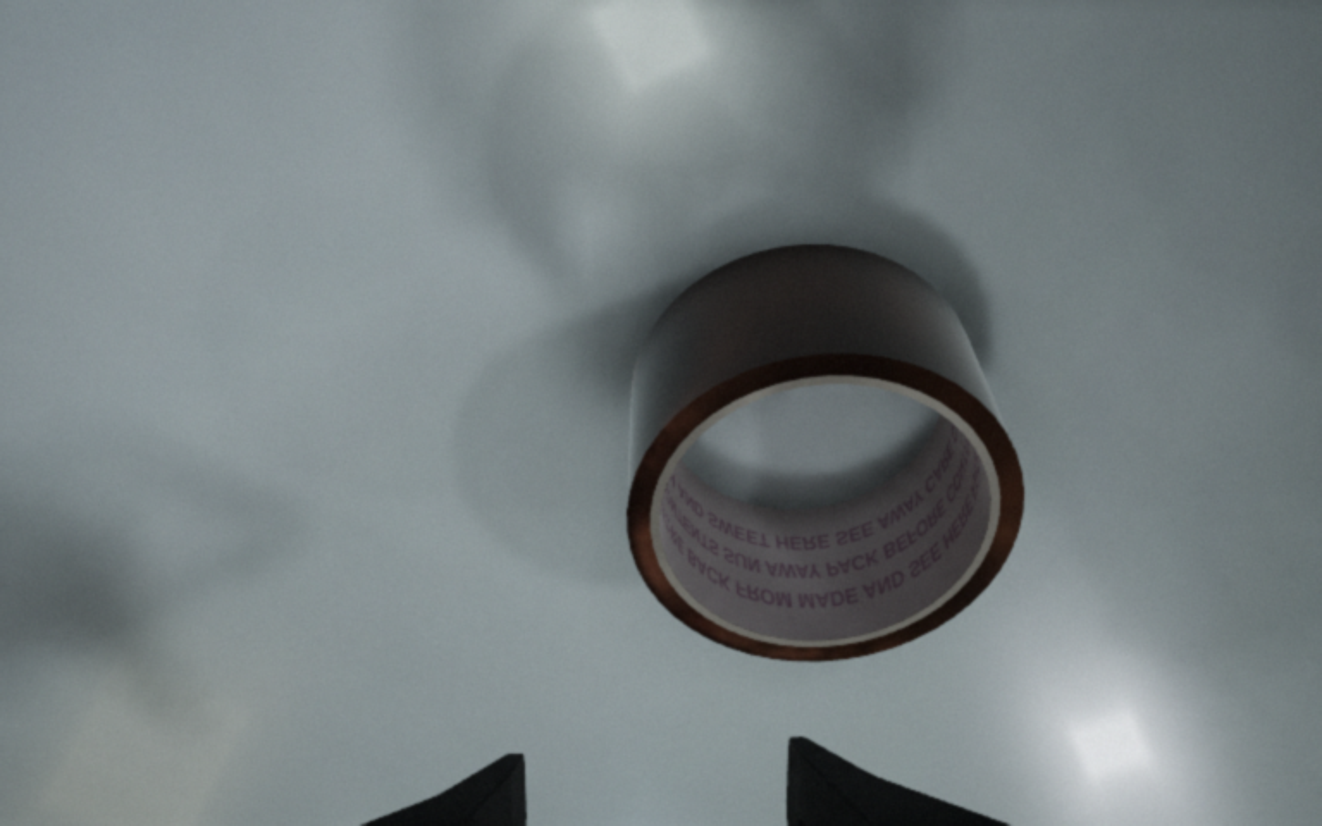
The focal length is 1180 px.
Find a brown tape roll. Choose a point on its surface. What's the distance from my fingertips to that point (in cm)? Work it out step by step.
Where the fingertips would meet: at (656, 781), depth ≈ 19.2 cm
Brown tape roll: at (911, 556), depth ≈ 28.4 cm
Ahead = object depth - fingertip depth = 28.4 - 19.2 = 9.2 cm
Right of the fingertips ≈ 6.1 cm
Down from the fingertips ≈ -2.5 cm
Total distance = √(ahead² + right² + down²) = √(9.2² + 6.1² + (-2.5)²) = 11.3 cm
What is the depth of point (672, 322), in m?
0.272
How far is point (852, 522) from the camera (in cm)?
30.6
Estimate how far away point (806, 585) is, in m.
0.291
